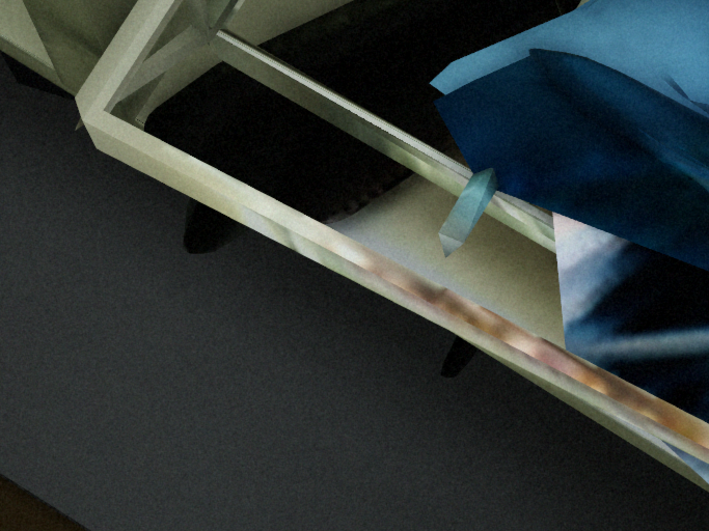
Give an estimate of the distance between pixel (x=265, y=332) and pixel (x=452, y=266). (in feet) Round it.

Somewhere around 3 ft.

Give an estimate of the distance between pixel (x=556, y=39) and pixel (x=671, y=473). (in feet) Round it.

Somewhere around 4 ft.

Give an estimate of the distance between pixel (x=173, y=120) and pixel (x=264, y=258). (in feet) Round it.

Somewhere around 3 ft.

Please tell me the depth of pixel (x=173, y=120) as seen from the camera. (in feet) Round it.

Maybe 2 ft.

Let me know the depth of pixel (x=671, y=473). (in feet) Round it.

Looks like 5 ft.

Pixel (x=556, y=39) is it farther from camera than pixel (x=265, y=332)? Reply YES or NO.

NO.

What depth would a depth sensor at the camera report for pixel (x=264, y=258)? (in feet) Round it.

Looks like 5 ft.

